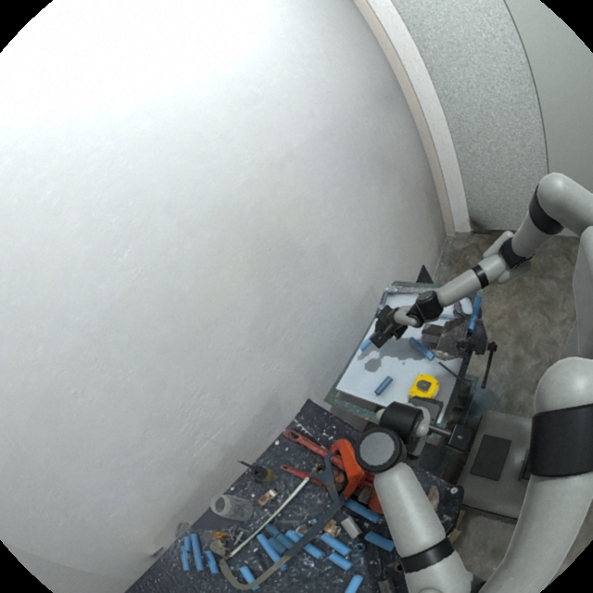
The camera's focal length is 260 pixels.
distance camera to the orange handled hacksaw at (x=359, y=473):
47 cm.
depth to the black handled hacksaw at (x=391, y=291):
105 cm.
pixel (x=102, y=271) range from camera:
48 cm.
distance camera to pixel (x=471, y=129):
148 cm.
pixel (x=245, y=152) depth from viewpoint:
71 cm.
